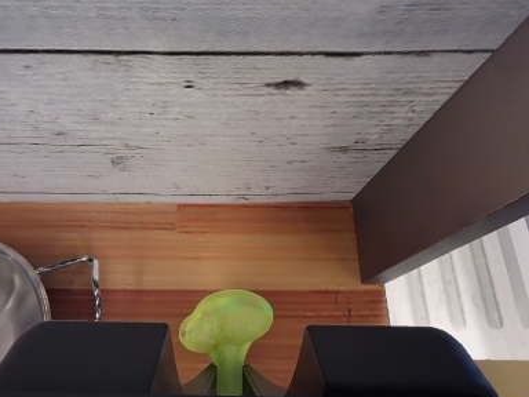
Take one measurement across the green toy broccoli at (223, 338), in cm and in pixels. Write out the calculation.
Real size ≈ 2.8 cm
Opposite edges: (183, 321), (247, 349)
Size in pixels = √((247 - 183)² + (349 - 321)²) = 70 px
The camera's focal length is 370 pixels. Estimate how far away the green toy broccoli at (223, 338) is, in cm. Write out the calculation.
Distance from the camera = focal length × real size / size in pixels = 370 × 2.8 / 70 = 14.8 cm
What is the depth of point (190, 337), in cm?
13.9
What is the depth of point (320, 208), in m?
0.209
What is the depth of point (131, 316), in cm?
18.8
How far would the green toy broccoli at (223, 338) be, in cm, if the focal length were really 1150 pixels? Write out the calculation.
Distance from the camera = focal length × real size / size in pixels = 1150 × 2.8 / 70 = 46.0 cm
